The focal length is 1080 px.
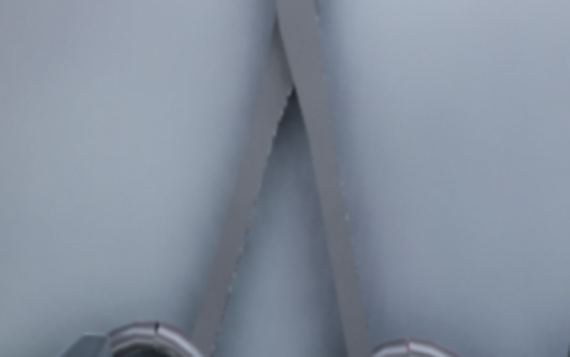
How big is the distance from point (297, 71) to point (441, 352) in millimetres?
34

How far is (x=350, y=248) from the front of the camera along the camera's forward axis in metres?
0.115

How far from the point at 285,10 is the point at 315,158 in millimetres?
16

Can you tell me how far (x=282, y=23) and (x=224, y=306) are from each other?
0.031 m

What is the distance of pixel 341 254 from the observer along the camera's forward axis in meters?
0.116

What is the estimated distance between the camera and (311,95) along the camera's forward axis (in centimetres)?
11.5

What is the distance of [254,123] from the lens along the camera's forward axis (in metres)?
0.117

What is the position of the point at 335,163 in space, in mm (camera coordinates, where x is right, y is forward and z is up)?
(5, 115, 2)

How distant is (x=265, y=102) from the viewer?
0.385 ft

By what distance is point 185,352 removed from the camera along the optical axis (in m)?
0.117

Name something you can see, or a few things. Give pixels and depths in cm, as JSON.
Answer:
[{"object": "small scissors", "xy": [297, 69], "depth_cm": 11.6}]

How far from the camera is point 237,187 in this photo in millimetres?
118

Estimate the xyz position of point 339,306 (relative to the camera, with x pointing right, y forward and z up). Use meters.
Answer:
(0.006, 0.116, -0.014)

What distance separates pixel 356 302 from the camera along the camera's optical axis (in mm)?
116

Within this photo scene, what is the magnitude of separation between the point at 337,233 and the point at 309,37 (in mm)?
21
